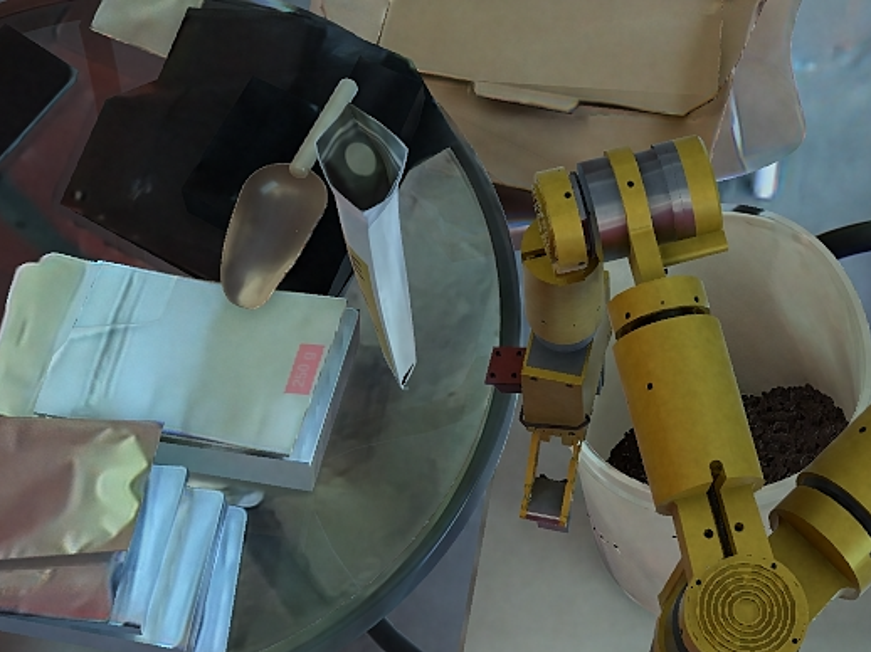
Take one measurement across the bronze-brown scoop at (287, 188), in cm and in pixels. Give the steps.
Actual size ~ 5.7 cm
Edges: (256, 171), (324, 209)
Apparent size = sqrt((324 - 256)**2 + (209 - 171)**2) = 78 px
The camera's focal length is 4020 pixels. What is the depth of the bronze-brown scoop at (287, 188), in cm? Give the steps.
Distance from the camera = focal length * actual size / apparent size = 4020 * 5.7 / 78 = 293.8 cm
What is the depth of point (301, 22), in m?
2.972
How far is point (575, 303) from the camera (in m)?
2.476
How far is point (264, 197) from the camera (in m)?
2.864
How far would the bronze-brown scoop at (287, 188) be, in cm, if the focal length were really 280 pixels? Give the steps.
Distance from the camera = focal length * actual size / apparent size = 280 * 5.7 / 78 = 20.5 cm
